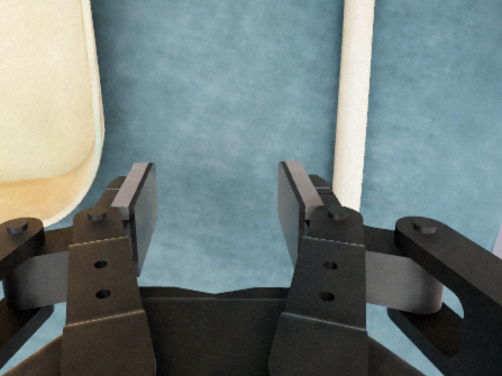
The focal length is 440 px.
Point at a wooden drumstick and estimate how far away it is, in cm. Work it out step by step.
Pixel: (353, 29)
Opposite edges: (343, 21), (372, 23)
Size in pixels = √((372 - 343)² + (23 - 21)²) = 29 px
Actual size ≈ 1.4 cm
Distance = focal length · actual size / size in pixels = 440 · 1.4 / 29 = 21.2 cm
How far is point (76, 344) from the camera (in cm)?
6.0
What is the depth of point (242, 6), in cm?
23.8
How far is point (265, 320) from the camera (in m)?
0.076
